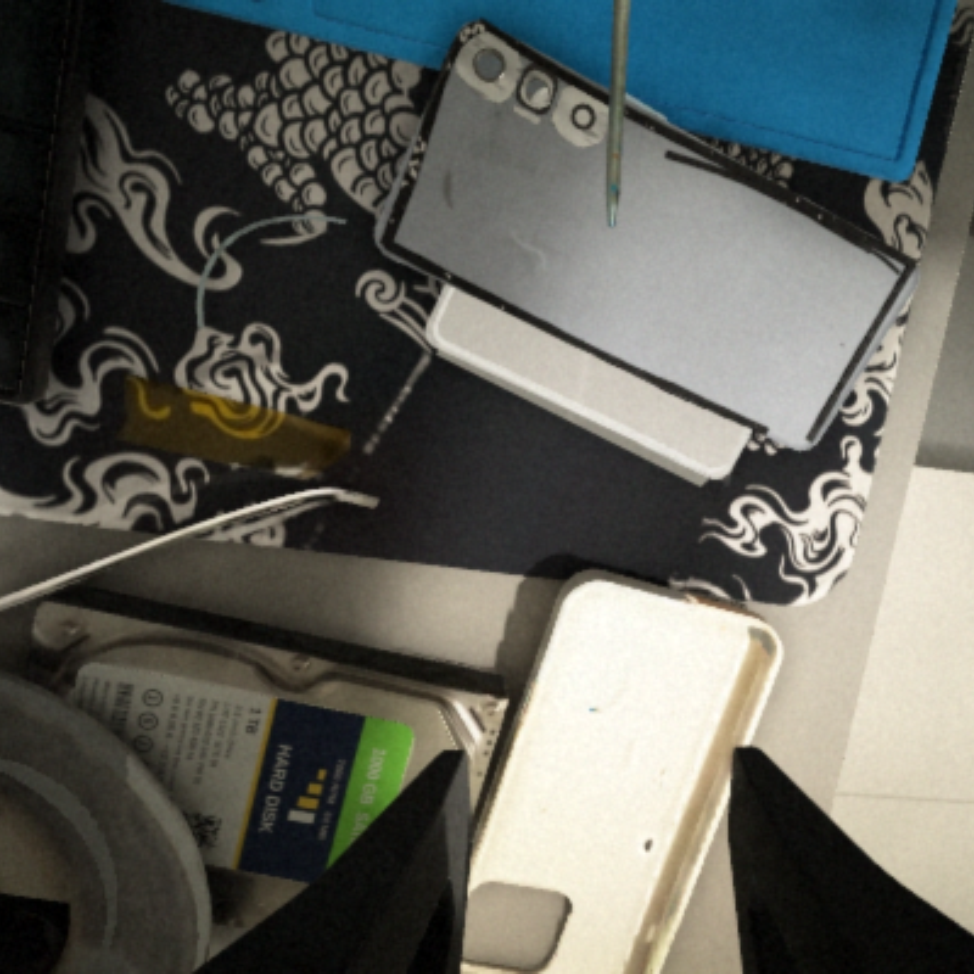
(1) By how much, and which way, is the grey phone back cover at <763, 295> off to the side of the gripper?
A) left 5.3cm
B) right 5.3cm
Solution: B
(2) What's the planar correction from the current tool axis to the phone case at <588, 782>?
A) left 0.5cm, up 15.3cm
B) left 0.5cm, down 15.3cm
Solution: B
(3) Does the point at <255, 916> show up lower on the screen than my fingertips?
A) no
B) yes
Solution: B
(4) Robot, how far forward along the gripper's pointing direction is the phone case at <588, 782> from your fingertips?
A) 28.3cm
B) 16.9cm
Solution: B
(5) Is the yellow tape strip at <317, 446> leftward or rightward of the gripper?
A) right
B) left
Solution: B
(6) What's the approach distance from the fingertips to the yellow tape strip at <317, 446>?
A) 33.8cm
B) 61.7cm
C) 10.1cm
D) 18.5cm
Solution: D
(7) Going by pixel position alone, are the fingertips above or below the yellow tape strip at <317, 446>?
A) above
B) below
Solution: B
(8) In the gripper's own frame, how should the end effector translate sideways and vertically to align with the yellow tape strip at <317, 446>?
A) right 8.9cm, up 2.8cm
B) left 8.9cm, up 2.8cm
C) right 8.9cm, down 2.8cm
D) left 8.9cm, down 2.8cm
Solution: D
